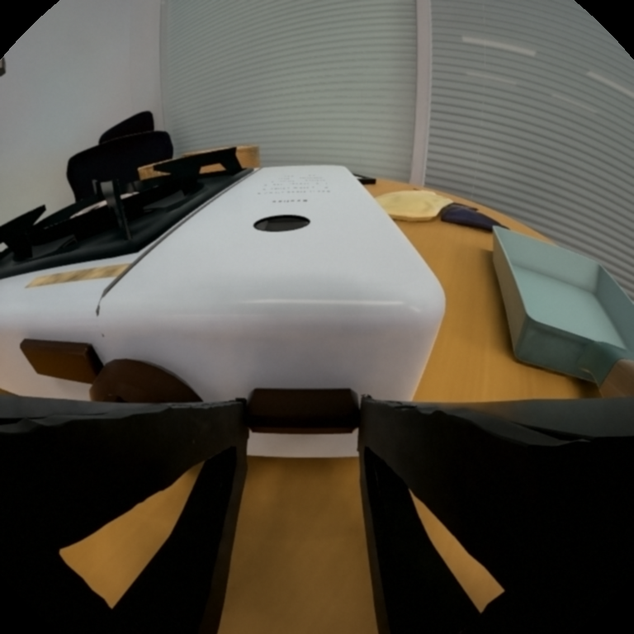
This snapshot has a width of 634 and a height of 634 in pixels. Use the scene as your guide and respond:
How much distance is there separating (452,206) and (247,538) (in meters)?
0.51

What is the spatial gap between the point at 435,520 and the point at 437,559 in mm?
67

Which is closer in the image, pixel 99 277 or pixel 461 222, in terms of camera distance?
pixel 99 277

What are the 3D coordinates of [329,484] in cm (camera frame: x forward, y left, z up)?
(9.9, -0.5, -6.7)

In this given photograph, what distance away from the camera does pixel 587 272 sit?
0.22 m

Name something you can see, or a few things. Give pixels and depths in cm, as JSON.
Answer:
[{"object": "light blue square pan", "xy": [575, 338], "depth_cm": 11.6}, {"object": "dark blue cloth", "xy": [471, 215], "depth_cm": 38.0}, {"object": "yellow cloth", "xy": [403, 201], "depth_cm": 39.7}]

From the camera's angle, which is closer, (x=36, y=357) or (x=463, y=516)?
(x=463, y=516)

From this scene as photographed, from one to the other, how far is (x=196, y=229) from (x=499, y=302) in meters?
0.23

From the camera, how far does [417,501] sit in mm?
91

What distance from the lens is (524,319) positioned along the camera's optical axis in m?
0.14

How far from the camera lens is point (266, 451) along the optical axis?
95 millimetres

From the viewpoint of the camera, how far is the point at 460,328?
7.03 inches

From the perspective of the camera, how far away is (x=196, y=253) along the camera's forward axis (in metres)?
0.08

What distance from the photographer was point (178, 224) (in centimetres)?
10.4

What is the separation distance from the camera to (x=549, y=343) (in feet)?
0.42

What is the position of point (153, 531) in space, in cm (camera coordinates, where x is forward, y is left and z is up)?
(7.5, 6.5, -8.5)

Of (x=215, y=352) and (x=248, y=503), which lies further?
(x=248, y=503)

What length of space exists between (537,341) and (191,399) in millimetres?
177
